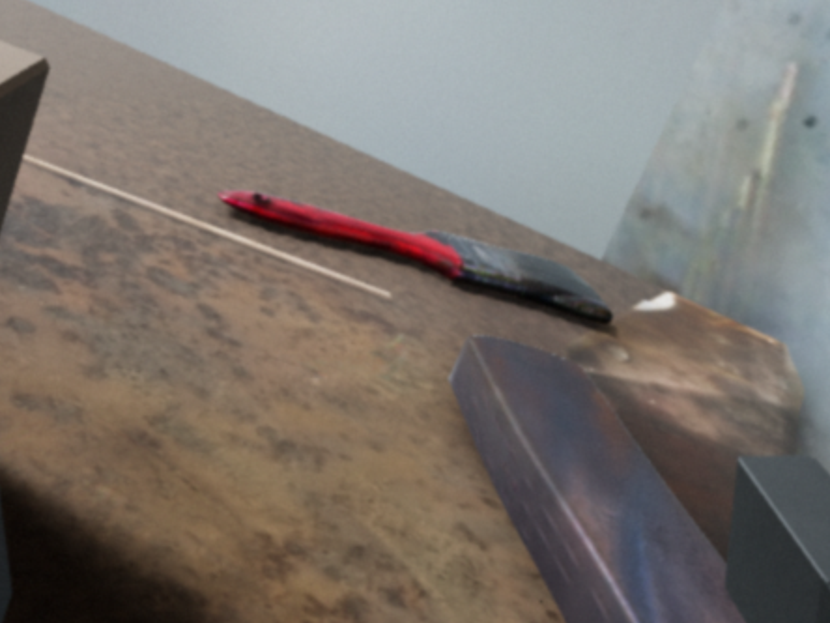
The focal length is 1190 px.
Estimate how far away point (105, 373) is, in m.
0.410
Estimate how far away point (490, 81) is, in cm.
81.8
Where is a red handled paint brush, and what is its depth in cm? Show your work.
Pixel: (522, 272)
Opposite edges: (229, 190), (603, 300)
Size in the image = √((603 - 229)² + (300 - 190)²) = 390 px
Real size ≈ 21.6 cm
Distance = focal length × real size / size in the image = 1190 × 21.6 / 390 = 65.9 cm
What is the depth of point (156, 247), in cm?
53.1
